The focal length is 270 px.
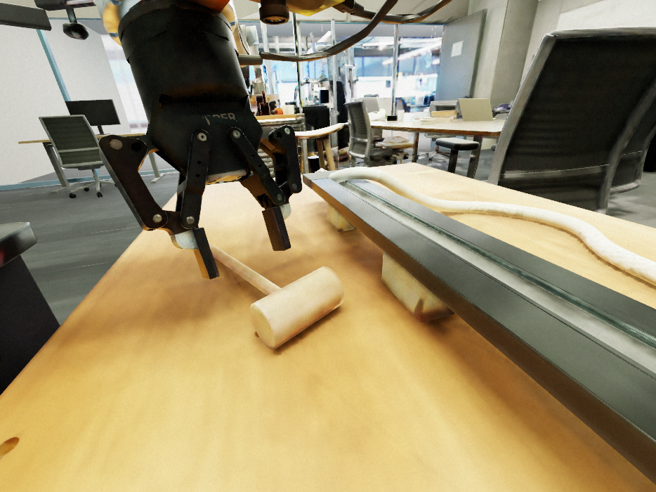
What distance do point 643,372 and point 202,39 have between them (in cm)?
25.8

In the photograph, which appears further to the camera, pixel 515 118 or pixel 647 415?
pixel 515 118

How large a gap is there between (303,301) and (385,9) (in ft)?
0.708

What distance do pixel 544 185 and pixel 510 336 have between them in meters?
1.244

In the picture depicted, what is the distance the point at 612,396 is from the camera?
0.088 m

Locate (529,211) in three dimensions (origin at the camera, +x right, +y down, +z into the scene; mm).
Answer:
(253, -44, 350)

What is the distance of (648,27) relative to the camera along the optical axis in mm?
767

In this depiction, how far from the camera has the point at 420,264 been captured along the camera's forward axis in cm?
16.4

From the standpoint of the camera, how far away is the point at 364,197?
315mm

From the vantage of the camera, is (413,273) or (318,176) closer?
(413,273)

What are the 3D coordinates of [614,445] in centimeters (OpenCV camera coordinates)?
(8.6, 6.0, 8.7)

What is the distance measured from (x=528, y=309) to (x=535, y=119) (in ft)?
3.697

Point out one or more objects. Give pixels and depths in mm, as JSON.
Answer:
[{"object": "long black beam", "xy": [433, 273], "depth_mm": 154}, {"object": "wooden mallet", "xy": [298, 303], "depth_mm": 181}, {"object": "stool", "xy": [298, 136], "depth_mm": 1343}, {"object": "white rope", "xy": [607, 252], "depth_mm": 256}]

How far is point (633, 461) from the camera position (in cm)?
8.3

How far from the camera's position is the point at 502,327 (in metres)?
0.117

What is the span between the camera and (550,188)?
106.7cm

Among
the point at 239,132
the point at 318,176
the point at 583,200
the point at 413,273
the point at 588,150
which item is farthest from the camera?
the point at 583,200

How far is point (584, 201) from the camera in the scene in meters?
1.100
